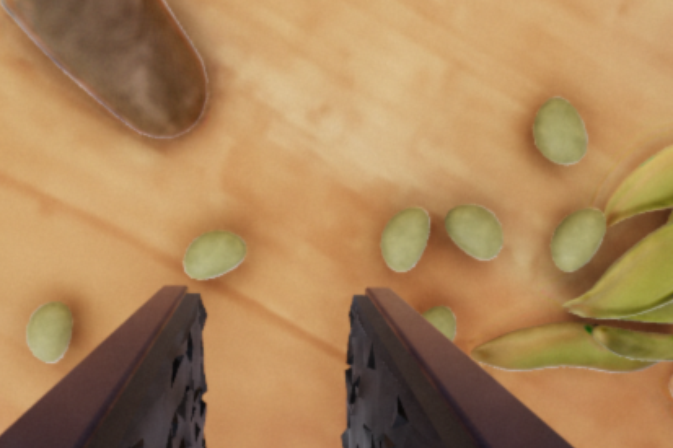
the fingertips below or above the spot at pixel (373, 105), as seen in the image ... below
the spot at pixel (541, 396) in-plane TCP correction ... 62 mm right, 22 mm down
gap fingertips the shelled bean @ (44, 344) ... 61 mm
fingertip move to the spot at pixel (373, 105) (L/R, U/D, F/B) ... 21 mm right, 43 mm up, 45 mm forward
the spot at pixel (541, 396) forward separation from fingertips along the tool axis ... 45 mm
